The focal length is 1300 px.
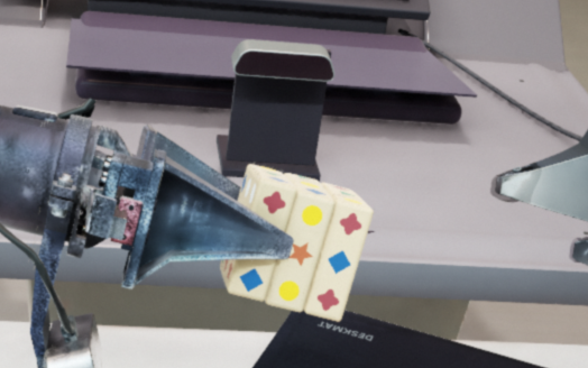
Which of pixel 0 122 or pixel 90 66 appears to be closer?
pixel 0 122

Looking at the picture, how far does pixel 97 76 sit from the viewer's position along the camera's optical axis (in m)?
1.127

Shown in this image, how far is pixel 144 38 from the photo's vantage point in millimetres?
1208

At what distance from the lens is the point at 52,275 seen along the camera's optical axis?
60.6 centimetres

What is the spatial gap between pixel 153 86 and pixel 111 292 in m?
0.182

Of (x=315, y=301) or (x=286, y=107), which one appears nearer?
(x=315, y=301)

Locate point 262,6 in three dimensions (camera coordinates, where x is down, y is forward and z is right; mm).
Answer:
(-178, 1296, -32)

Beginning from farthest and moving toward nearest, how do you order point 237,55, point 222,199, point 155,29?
point 155,29, point 237,55, point 222,199

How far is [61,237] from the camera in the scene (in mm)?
604

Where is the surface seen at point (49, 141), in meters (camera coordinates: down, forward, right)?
(-0.020, 0.599, -0.113)

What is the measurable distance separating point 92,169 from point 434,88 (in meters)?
0.572

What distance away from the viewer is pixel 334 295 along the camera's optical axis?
2.036ft

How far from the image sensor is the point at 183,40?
3.996 ft

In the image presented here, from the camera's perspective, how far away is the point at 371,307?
1.139 meters

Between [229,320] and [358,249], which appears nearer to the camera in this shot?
[358,249]

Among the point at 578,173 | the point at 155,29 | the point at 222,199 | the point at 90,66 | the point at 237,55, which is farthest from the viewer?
the point at 155,29

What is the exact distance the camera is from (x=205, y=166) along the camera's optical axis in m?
0.663

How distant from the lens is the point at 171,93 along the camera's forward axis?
113.3 cm

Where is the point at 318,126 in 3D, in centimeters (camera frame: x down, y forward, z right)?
(-4.7, 104.4, 1.9)

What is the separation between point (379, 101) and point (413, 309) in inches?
7.39

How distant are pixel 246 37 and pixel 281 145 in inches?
9.66

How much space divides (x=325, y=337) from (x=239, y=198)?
0.206 meters

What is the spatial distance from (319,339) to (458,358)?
90 mm
